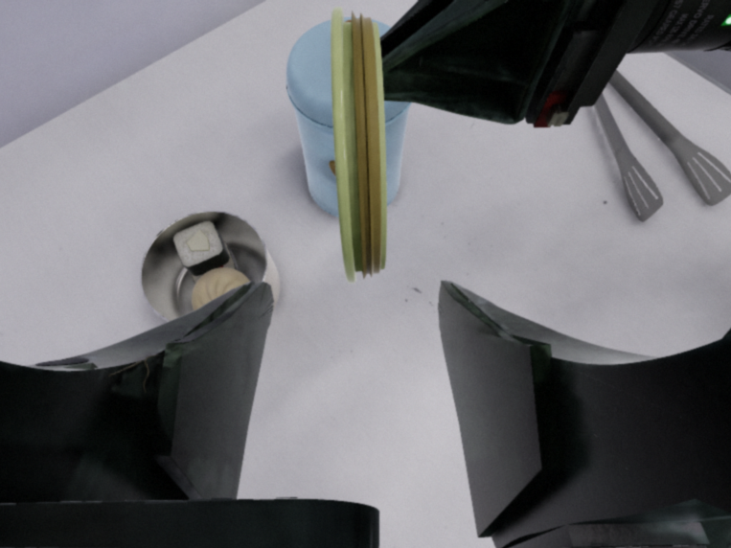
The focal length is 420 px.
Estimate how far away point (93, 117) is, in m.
0.534
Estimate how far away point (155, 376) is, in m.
0.078
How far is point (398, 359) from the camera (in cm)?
41.5
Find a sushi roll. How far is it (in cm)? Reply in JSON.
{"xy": [196, 253], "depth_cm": 39.7}
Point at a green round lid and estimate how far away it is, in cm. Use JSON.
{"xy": [360, 125], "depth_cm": 13.8}
